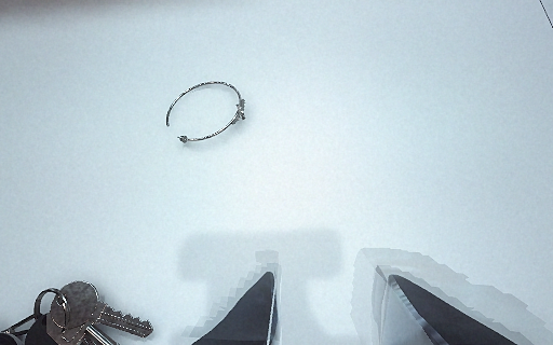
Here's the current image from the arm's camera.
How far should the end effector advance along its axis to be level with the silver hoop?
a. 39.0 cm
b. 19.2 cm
b. 19.2 cm
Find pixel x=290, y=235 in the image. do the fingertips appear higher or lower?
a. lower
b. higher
a. lower
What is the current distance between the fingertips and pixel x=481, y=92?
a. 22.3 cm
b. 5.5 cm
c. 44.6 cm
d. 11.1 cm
a. 22.3 cm
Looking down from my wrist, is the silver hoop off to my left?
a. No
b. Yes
b. Yes
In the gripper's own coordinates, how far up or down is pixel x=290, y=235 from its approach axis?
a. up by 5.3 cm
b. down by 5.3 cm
b. down by 5.3 cm
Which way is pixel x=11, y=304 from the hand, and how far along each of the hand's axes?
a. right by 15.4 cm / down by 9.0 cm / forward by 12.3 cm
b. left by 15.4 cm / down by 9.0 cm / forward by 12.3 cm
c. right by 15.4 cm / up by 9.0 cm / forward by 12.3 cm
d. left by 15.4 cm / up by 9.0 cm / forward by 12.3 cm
b. left by 15.4 cm / down by 9.0 cm / forward by 12.3 cm
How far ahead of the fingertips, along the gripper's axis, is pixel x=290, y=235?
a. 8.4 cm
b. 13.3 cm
b. 13.3 cm
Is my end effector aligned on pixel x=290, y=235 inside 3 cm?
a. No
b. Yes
a. No
